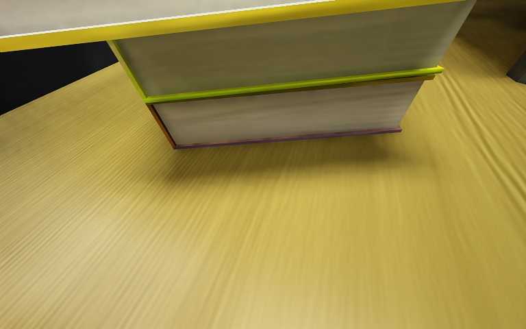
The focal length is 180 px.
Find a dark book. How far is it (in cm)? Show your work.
Location: (209, 120)
Edges: (161, 128), (410, 103)
Size in the image = √((410 - 161)² + (128 - 103)²) = 250 px
True size ≈ 16.7 cm
Depth = focal length · true size / size in the image = 180 · 16.7 / 250 = 12.0 cm
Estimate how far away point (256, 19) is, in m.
0.04
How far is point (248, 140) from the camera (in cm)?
13.3
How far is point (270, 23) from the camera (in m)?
0.08
